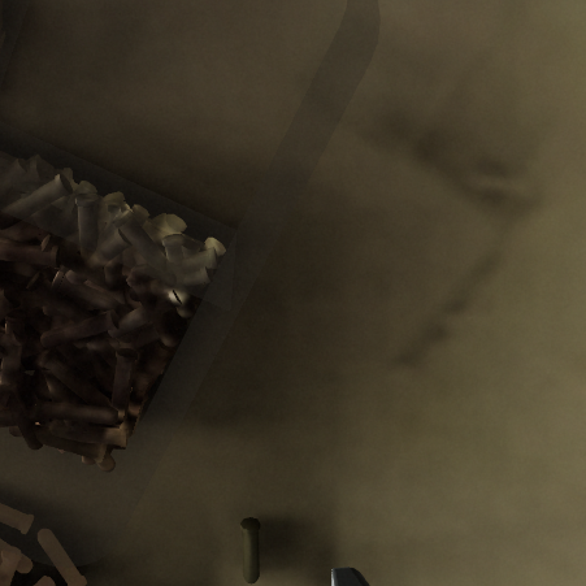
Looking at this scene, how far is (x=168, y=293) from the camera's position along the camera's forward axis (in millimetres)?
90

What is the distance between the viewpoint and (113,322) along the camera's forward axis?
0.091 metres

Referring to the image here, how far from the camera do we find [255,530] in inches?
4.32

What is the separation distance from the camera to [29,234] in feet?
0.293

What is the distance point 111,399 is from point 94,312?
11 mm

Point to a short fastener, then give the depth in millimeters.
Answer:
[252, 539], 111 millimeters

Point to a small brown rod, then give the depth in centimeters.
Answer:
[98, 416], 9.4 centimeters

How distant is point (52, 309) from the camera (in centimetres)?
9.2

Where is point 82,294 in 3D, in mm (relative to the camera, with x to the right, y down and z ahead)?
(-21, 0, 91)

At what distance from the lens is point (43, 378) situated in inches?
3.83

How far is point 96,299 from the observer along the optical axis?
9.1 cm

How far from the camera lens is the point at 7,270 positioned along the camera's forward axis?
0.298 ft

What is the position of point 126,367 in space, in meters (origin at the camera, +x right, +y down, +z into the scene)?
(-0.017, 0.008, 0.094)
